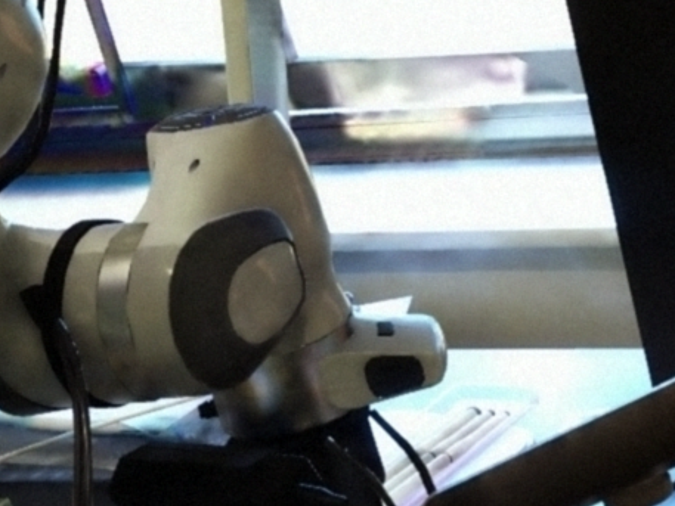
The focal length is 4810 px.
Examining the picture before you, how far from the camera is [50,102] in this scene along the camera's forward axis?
2465mm

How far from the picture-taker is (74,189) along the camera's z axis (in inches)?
155.27

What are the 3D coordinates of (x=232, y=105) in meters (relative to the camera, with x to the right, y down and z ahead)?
(-0.057, -0.080, 2.603)

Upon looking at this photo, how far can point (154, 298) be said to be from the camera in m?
2.498

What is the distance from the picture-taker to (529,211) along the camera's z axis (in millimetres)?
3554

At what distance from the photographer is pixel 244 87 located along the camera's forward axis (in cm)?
316.9

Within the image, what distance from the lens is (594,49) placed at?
2.898 m

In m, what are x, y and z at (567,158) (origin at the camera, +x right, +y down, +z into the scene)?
(0.174, -0.071, 3.644)

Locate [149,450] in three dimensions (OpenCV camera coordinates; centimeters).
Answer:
(-10.3, 10.8, 263.3)

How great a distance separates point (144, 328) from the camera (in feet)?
8.212

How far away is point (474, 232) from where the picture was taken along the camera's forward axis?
3.553 metres

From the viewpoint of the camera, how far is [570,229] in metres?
3.494
